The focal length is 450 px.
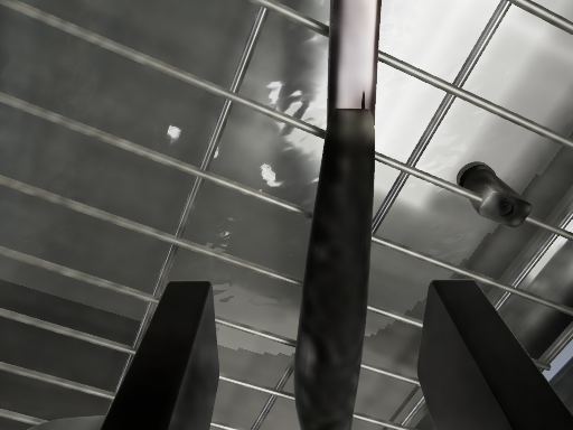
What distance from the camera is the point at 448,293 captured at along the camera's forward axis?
0.232 feet

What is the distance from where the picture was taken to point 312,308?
0.14 m

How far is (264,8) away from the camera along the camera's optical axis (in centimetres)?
12.3

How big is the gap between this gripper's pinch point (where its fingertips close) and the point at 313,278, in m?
0.06

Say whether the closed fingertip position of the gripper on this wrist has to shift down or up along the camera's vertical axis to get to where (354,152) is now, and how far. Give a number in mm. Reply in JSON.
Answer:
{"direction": "up", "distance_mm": 37}

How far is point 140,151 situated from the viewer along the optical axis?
0.14 meters

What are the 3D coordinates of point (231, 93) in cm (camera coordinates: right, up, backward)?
(-1.6, 3.5, -13.2)

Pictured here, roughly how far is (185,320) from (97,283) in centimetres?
11.1

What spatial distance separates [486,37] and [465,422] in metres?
0.11

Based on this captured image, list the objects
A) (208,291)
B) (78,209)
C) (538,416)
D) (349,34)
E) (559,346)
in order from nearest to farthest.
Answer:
(538,416), (208,291), (349,34), (78,209), (559,346)

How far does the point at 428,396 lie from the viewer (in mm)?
77

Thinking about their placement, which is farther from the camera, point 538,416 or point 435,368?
point 435,368

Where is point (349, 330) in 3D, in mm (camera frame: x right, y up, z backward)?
(21, -38, -147)

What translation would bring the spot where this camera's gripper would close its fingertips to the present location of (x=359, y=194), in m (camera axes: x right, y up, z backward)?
(0.015, 0.026, -0.049)

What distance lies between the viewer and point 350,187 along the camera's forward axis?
0.13m

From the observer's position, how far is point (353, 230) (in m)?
0.13

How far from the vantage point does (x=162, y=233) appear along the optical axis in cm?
15.3

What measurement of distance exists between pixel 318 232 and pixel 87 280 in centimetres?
8.5

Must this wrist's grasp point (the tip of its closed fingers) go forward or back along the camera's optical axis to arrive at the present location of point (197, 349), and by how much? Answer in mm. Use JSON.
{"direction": "back", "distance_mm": 18}

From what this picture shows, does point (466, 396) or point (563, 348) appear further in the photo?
point (563, 348)

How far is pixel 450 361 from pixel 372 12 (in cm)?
8.7

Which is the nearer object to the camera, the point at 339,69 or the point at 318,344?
the point at 339,69

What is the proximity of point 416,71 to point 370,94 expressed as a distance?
0.02 metres

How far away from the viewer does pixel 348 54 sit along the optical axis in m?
0.12

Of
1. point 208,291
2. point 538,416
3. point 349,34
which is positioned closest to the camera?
point 538,416

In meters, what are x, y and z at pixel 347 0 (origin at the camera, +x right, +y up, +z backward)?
(0.015, 0.054, -0.113)
